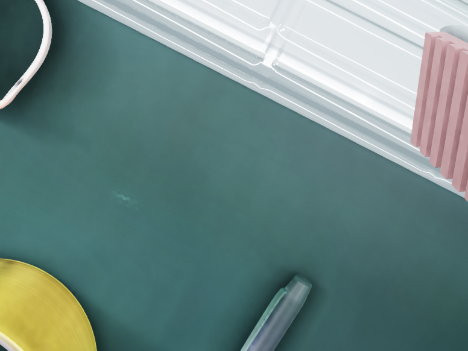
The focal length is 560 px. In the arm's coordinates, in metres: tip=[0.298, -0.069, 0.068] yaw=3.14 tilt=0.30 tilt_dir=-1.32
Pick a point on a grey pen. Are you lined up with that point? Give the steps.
Grey pen: at (282, 304)
Going straight down, the gripper lands at: (201, 74)
Offset right in the picture: about 0.028 m
Offset up in the picture: about -0.089 m
Picture right, in the arm's axes = (cos(yaw), sin(yaw)) = (cos(3.14), sin(3.14)) = (-1.000, 0.002)
Picture up, in the arm's axes = (-sin(yaw), cos(yaw)) = (-0.002, -1.000)
Move = offset right * picture right + offset up * picture up = 0.028 * (-1.000, 0.002) + (-0.089) * (-0.002, -1.000) = (-0.028, 0.089) m
Target = tip + move = (0.298, -0.069) + (-0.028, 0.089) = (0.270, 0.020) m
Length of the move = sqrt((-0.028)^2 + 0.089^2) = 0.093 m
Lined up (within 0.02 m)? 0.093 >= 0.02, so no
